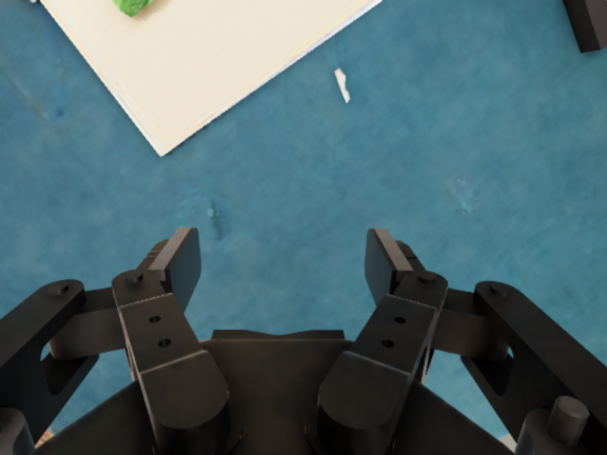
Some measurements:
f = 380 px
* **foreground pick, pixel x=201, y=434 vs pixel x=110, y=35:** pixel x=201, y=434
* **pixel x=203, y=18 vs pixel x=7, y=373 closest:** pixel x=7, y=373
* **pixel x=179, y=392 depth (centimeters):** 6.0
